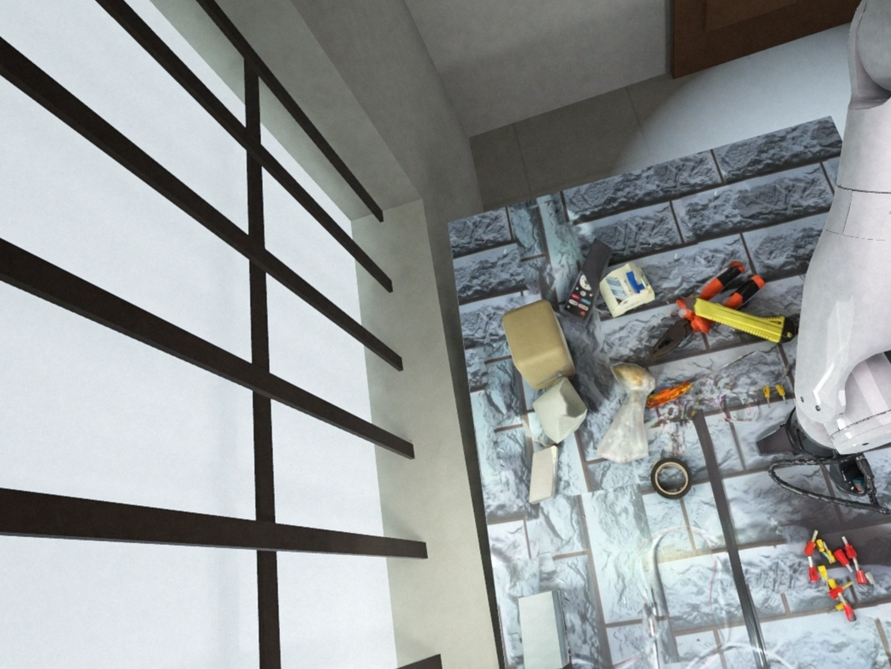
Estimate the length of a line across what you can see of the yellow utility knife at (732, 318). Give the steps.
True size ≈ 15.1 cm
Edges: (690, 310), (794, 332)
Apparent size = sqrt((794 - 690)^2 + (332 - 310)^2) = 106 px
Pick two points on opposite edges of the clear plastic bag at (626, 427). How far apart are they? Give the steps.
True size ≈ 14.4 cm
Edges: (620, 463), (637, 365)
Apparent size = sqrt((637 - 620)^2 + (463 - 365)^2) = 99 px
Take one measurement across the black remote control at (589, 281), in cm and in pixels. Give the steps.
True size ≈ 13.3 cm
Edges: (574, 318), (606, 244)
Apparent size = sqrt((606 - 574)^2 + (318 - 244)^2) = 81 px
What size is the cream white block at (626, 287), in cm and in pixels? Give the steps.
True size ≈ 7.2 cm
Edges: (604, 299), (646, 278)
Apparent size = sqrt((646 - 604)^2 + (299 - 278)^2) = 47 px
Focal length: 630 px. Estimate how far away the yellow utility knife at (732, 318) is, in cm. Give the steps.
Depth = focal length * true size / apparent size = 630 * 15.1 / 106 = 89.7 cm
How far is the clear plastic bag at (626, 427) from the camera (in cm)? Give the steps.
Depth = focal length * true size / apparent size = 630 * 14.4 / 99 = 91.6 cm
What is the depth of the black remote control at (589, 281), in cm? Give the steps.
Depth = focal length * true size / apparent size = 630 * 13.3 / 81 = 103.4 cm
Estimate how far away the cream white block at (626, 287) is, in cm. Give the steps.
Depth = focal length * true size / apparent size = 630 * 7.2 / 47 = 96.5 cm
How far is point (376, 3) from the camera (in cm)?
131.4
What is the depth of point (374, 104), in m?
1.080
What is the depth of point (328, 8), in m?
0.966
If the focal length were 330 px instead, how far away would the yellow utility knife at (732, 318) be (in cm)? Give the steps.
Depth = focal length * true size / apparent size = 330 * 15.1 / 106 = 47.0 cm
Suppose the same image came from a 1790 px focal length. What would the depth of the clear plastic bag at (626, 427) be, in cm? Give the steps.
Depth = focal length * true size / apparent size = 1790 * 14.4 / 99 = 260.4 cm
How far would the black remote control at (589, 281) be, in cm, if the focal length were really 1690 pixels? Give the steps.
Depth = focal length * true size / apparent size = 1690 * 13.3 / 81 = 277.5 cm
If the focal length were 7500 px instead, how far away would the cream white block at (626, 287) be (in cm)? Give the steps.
Depth = focal length * true size / apparent size = 7500 * 7.2 / 47 = 1148.9 cm
